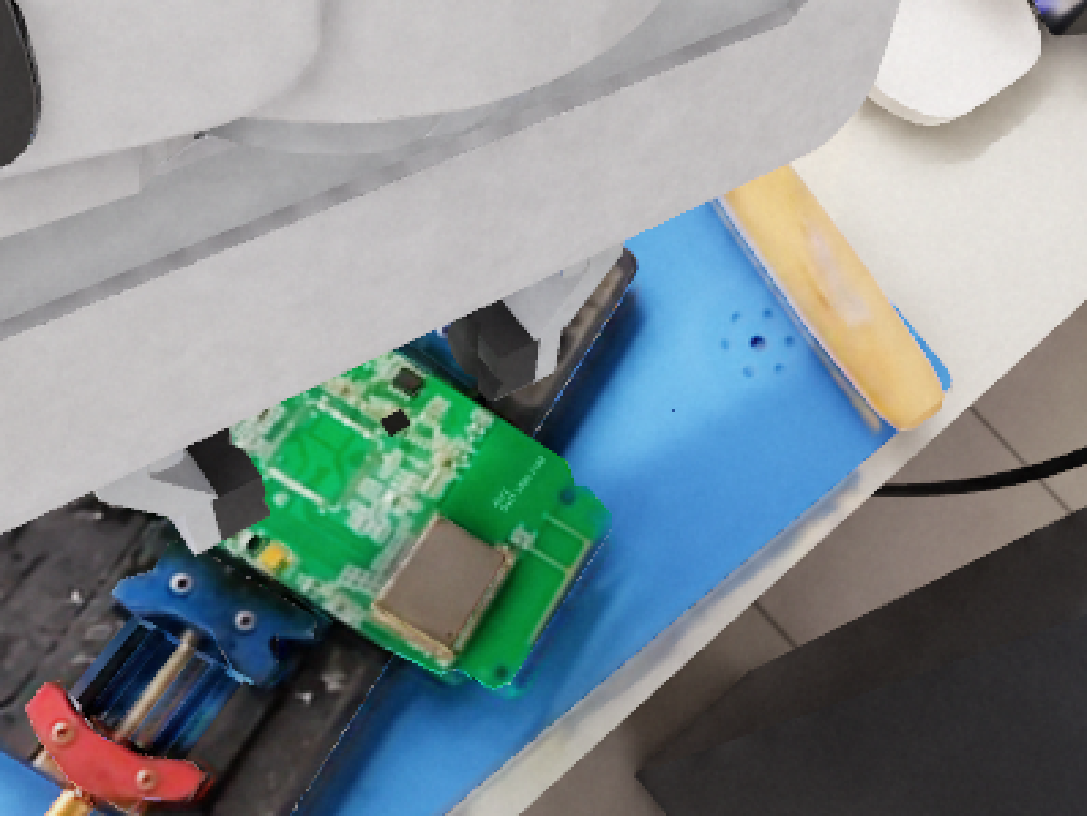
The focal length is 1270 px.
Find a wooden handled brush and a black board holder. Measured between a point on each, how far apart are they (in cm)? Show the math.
Wooden handled brush: pixel (820, 244), depth: about 30.6 cm
Black board holder: pixel (39, 637), depth: about 24.0 cm
Offset in the image plane: about 17.8 cm
Depth offset = 30.6 - 24.0 = 6.6 cm
Total distance = sqrt(offset in the image plane^2 + depth offset^2) = sqrt(17.8^2 + 6.6^2) = 19.0 cm
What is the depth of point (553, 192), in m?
0.192
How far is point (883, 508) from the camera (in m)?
1.220
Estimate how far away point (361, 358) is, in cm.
19.4
